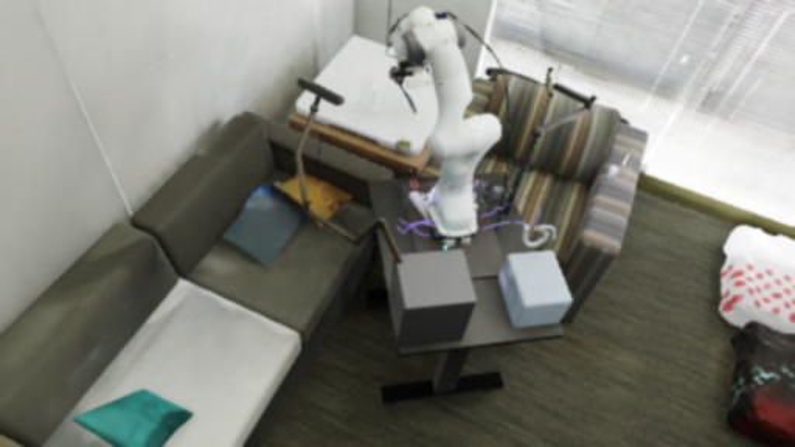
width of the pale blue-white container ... 0.20 m
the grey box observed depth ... 1.70 m
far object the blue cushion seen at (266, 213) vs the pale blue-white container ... the blue cushion
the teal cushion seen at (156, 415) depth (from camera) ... 1.81 m
